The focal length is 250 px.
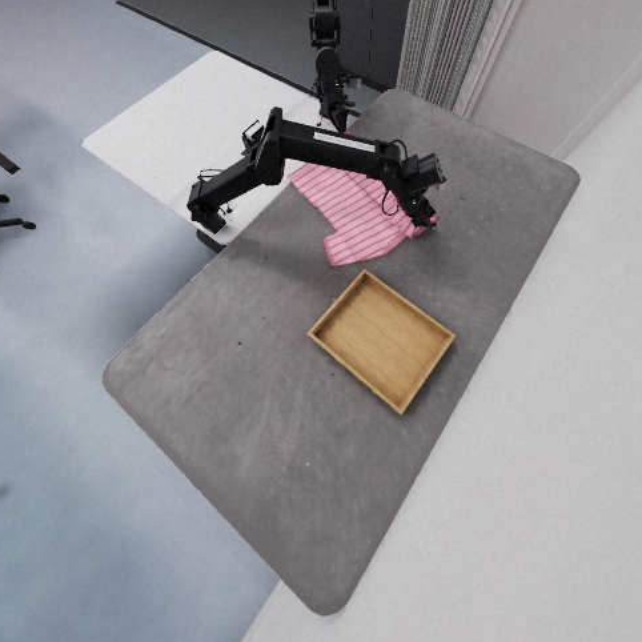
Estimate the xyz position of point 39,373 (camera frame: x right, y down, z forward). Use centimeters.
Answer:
(-150.2, 24.0, 159.4)

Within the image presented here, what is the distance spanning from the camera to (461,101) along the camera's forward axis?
1286mm

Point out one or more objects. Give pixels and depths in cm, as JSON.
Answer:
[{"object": "box", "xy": [361, 341], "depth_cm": 65.2}]

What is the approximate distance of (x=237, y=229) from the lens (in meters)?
0.78

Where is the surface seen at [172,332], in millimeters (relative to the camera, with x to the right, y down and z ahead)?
(-382, 10, 727)

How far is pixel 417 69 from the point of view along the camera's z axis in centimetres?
127.7

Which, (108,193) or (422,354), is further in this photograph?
(108,193)

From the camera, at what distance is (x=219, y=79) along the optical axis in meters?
0.94

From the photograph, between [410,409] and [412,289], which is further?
[412,289]

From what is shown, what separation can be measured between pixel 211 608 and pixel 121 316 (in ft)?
4.80

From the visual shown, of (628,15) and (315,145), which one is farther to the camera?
(628,15)

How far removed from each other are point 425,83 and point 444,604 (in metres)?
2.16

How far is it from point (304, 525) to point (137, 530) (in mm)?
1191

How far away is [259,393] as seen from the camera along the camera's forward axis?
66.2cm

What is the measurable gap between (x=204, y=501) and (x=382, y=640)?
1.18 meters

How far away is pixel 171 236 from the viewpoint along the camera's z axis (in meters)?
1.71

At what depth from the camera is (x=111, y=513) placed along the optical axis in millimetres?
1385

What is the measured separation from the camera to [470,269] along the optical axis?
65.9 cm
